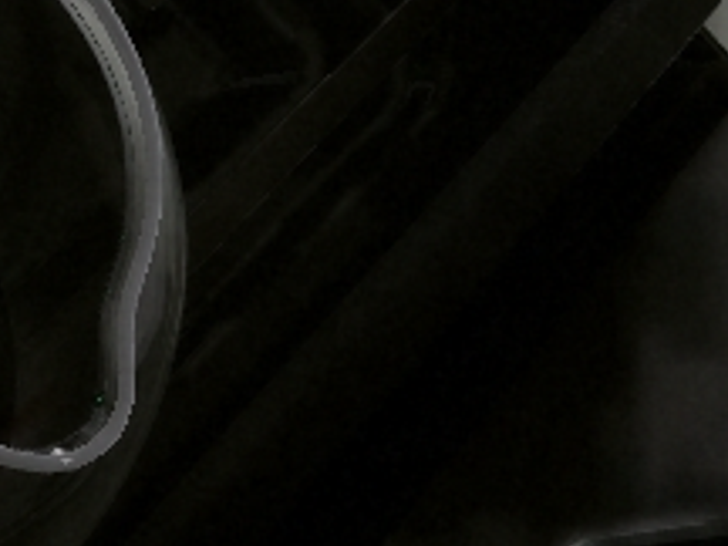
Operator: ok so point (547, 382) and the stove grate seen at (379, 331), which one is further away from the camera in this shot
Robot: stove grate seen at (379, 331)
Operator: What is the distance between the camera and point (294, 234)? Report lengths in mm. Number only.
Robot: 556
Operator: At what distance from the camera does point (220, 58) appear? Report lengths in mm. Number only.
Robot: 592
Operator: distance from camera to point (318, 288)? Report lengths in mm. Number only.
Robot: 549
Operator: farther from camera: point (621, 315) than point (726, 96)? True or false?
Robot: False.
